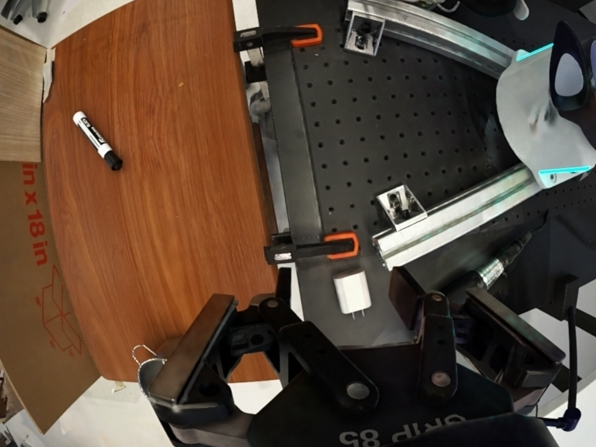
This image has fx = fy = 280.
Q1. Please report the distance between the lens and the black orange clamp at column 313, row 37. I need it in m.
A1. 0.299 m.

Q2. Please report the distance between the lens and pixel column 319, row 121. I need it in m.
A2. 0.319 m.

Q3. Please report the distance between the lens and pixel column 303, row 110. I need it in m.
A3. 0.318 m.

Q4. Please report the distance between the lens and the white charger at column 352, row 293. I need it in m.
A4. 0.329 m.

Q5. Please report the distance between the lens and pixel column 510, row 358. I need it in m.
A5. 0.075 m.

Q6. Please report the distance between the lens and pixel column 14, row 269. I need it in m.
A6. 0.246 m.

